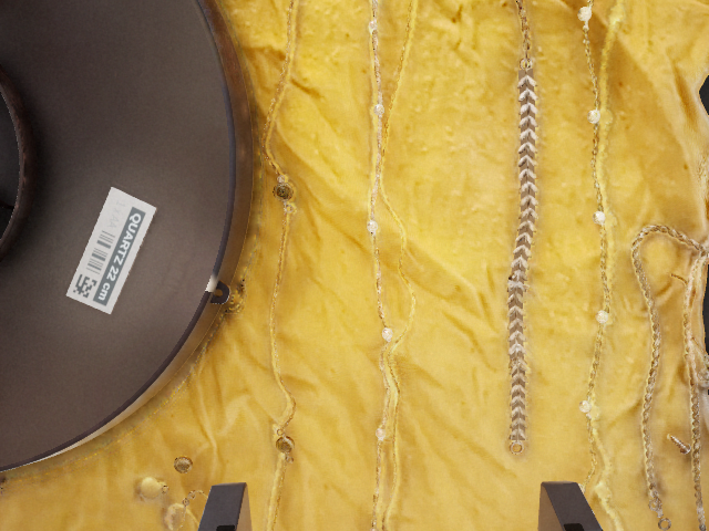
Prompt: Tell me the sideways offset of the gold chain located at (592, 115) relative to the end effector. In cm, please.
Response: 6.6 cm to the right

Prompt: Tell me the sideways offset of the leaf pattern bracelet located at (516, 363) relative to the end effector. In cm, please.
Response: 4.5 cm to the right

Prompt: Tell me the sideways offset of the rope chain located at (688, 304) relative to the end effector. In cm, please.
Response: 9.9 cm to the right

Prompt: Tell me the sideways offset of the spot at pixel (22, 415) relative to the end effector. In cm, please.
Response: 11.2 cm to the left

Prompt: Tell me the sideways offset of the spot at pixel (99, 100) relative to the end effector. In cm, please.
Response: 8.3 cm to the left

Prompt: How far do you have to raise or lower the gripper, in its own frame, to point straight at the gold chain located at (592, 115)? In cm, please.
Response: 8.2 cm up

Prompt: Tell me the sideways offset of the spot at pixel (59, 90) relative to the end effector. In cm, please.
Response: 9.4 cm to the left

